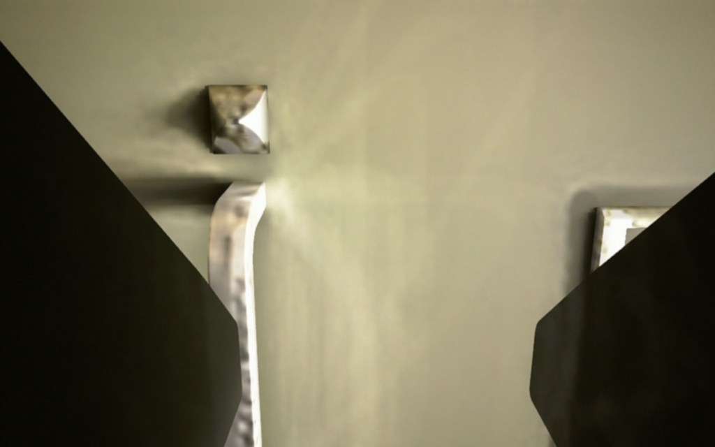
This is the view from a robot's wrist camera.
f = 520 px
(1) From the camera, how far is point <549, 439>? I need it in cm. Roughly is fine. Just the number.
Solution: 16
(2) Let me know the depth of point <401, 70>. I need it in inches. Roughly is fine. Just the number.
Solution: 5
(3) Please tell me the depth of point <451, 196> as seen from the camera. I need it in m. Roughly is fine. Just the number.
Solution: 0.14
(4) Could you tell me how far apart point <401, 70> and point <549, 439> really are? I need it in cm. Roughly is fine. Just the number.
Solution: 12
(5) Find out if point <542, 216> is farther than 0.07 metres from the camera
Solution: yes
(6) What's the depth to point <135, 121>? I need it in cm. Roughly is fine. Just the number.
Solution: 13
